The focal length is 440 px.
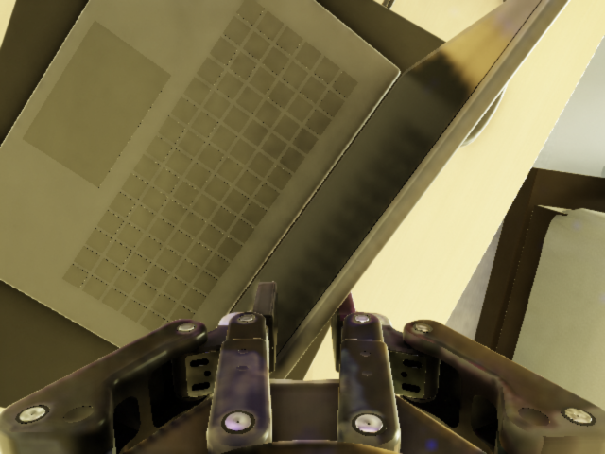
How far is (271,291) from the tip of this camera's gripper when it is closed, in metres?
0.022

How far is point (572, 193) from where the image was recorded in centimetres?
134.6

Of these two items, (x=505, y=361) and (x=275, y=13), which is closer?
(x=505, y=361)

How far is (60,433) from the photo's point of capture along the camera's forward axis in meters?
0.088

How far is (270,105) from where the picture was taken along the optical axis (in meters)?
0.358

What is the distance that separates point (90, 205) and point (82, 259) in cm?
4.7

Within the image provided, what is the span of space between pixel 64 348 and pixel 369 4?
413 mm

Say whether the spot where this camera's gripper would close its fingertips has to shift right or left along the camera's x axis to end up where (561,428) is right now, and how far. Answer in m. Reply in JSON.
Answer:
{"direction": "right", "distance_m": 0.052}

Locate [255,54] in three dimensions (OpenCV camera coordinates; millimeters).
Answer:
(-37, -138, 349)

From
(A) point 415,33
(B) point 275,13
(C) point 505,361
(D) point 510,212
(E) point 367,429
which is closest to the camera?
(E) point 367,429

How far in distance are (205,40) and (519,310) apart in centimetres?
131.8

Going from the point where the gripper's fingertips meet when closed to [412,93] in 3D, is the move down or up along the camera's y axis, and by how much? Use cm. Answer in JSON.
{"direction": "up", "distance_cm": 11.1}

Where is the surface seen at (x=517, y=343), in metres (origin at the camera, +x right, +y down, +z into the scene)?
(0.651, 0.353, 1.318)

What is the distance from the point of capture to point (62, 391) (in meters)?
0.102

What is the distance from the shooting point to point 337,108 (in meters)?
0.363

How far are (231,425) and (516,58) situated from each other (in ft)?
0.445

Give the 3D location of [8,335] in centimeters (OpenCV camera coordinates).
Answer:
(-26.7, 9.9, 39.7)

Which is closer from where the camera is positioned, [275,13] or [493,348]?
[275,13]

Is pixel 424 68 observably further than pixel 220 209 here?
No

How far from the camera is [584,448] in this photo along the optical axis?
0.088 metres

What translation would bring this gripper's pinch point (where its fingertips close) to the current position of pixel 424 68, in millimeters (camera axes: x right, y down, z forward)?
(75, -131, 83)

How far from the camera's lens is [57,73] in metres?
0.340

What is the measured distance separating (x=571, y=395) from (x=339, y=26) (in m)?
0.322

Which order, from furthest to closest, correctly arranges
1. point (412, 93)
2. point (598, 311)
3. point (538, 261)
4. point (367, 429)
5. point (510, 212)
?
point (510, 212) > point (538, 261) > point (598, 311) > point (412, 93) > point (367, 429)

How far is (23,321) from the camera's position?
1.299 feet

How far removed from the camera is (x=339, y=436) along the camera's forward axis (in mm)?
84

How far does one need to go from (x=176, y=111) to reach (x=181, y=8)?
0.253ft
